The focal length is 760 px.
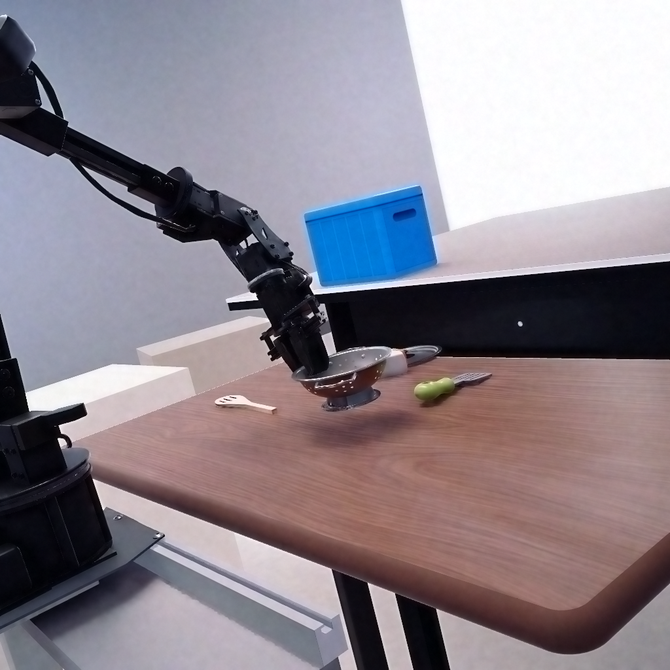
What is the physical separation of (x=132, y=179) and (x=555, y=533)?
45.9cm

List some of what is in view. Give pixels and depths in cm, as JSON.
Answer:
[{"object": "light slotted wooden spoon", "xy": [233, 402], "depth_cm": 92.1}, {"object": "gray pot lid", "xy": [412, 352], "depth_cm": 97.9}, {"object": "slotted spatula", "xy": [423, 394], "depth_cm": 72.8}, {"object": "blue bin", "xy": [353, 227], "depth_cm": 101.7}, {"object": "metal colander", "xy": [330, 381], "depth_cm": 67.2}]

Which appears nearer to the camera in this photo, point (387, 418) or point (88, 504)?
point (88, 504)

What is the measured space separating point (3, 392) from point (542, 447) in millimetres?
403

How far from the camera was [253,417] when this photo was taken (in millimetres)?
851

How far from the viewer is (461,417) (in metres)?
0.67

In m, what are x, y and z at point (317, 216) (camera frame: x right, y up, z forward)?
(-0.025, 0.168, 1.071)

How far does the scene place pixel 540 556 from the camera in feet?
1.33

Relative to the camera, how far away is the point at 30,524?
1.820 ft

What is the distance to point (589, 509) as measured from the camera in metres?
0.45

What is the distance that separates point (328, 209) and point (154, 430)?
0.38 m

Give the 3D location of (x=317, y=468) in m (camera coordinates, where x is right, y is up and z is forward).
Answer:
(-0.015, -0.111, 0.632)

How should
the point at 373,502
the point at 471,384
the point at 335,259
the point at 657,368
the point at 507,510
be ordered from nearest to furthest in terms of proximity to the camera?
the point at 507,510 → the point at 373,502 → the point at 657,368 → the point at 471,384 → the point at 335,259

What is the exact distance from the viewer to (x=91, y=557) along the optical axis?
58.1 cm

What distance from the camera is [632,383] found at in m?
0.65

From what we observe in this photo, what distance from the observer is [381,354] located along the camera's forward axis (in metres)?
0.73

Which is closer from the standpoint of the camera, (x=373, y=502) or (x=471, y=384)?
(x=373, y=502)

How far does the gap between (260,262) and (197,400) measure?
1.083 ft
